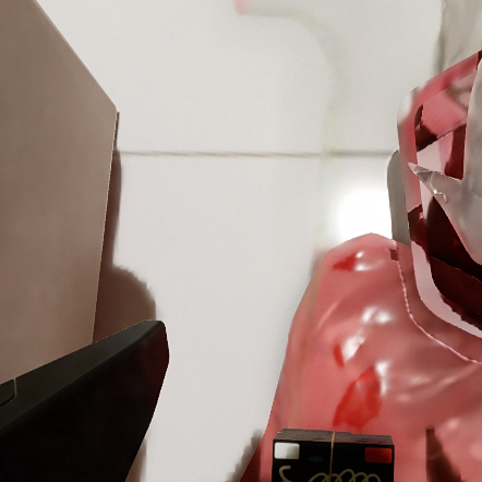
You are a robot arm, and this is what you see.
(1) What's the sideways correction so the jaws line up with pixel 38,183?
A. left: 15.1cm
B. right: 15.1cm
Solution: A. left: 15.1cm
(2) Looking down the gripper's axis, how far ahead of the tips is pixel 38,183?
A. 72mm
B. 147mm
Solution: B. 147mm
